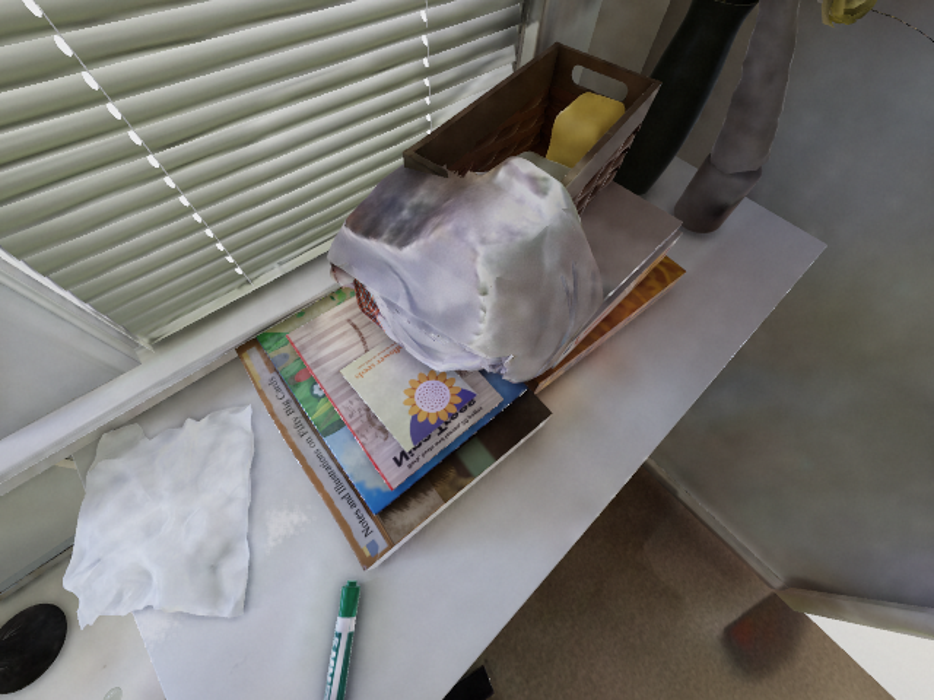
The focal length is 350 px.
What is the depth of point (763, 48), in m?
0.433
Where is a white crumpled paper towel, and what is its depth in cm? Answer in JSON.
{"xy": [145, 541], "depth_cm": 35.7}
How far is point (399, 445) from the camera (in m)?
0.366
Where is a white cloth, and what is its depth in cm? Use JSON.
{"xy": [499, 245], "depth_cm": 26.2}
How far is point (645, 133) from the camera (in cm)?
56.6
